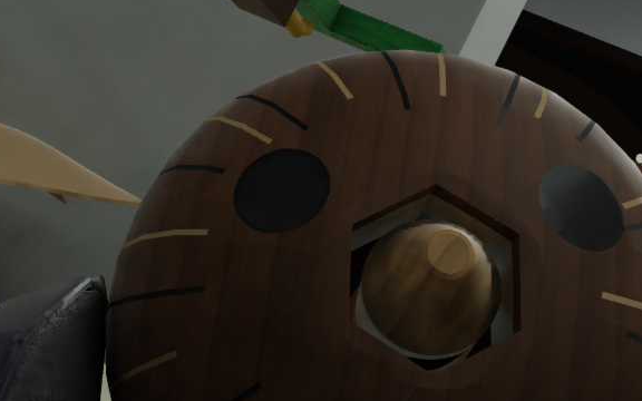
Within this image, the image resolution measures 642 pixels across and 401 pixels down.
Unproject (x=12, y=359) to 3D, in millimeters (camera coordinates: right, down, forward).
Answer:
(-26, 13, 68)

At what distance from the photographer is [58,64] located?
0.817 meters

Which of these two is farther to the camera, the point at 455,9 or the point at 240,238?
the point at 455,9

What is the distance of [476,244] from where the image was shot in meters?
0.071

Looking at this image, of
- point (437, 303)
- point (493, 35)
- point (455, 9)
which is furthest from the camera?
point (493, 35)

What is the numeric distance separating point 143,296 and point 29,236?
0.765 m

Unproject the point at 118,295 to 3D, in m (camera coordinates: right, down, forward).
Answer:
(-0.022, 0.010, 0.087)

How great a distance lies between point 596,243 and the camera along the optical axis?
7.4 centimetres

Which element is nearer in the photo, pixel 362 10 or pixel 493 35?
pixel 362 10

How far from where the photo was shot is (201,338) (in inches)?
2.92

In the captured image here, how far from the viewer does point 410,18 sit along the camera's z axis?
74.1cm

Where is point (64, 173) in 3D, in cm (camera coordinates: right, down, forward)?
(-17.2, -1.8, 54.3)

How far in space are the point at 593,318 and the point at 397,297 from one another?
1.7 centimetres

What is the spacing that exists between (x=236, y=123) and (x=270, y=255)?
19mm

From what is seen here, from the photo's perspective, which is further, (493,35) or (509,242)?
(493,35)

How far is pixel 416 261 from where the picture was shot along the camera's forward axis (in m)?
0.067

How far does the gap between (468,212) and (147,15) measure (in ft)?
2.533

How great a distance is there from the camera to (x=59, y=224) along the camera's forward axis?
791 millimetres

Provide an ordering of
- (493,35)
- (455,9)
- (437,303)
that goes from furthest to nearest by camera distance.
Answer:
(493,35)
(455,9)
(437,303)

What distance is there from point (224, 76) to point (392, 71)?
0.704 m

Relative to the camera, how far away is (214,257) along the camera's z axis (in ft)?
0.247

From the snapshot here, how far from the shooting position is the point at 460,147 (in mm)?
75

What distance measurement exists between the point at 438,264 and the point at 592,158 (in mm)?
24
